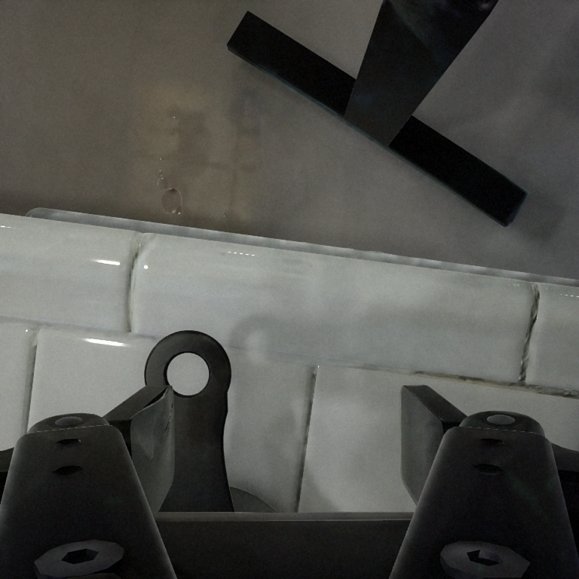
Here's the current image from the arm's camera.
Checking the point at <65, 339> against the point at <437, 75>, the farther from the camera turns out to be the point at <437, 75>.
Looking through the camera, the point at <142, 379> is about twenty-three centimetres away.
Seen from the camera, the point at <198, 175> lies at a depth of one hundred fourteen centimetres.
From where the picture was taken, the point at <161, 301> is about twenty-three centimetres away.
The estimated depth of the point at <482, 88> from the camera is one hundred thirteen centimetres.
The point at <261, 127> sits one hundred thirteen centimetres from the camera.
